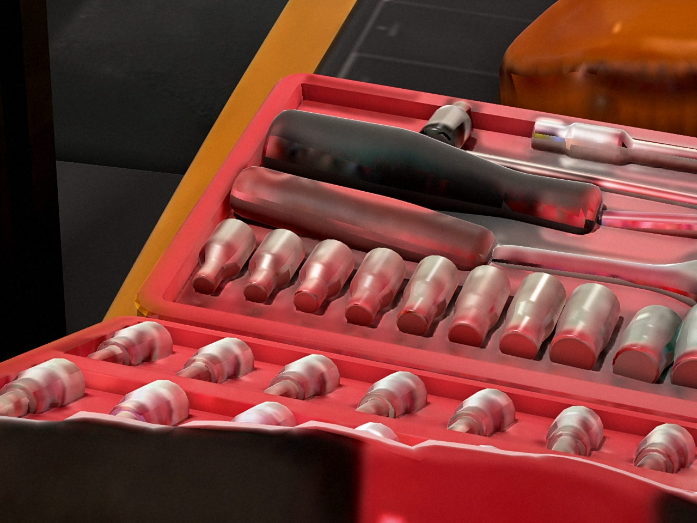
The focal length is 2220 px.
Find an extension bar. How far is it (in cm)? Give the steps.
Location: (573, 140)
Edge pixels: (612, 164), (618, 129)
Span in the image = √((618 - 612)² + (164 - 129)²) = 36 px
Physical span ≈ 1.0 cm
Depth = focal length · physical span / span in the image = 2220 · 1.0 / 36 = 61.7 cm
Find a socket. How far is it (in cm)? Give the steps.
Location: (591, 306)
Edge pixels: (560, 316), (609, 337)
Span in the image = √((609 - 560)² + (337 - 316)²) = 53 px
Physical span ≈ 1.3 cm
Depth = focal length · physical span / span in the image = 2220 · 1.3 / 53 = 54.5 cm
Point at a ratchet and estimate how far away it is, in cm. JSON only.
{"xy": [251, 196], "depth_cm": 59.0}
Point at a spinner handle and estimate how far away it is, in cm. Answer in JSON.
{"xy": [346, 142], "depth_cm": 60.6}
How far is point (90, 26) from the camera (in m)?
2.056
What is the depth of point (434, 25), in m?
0.735
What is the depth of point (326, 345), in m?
0.541
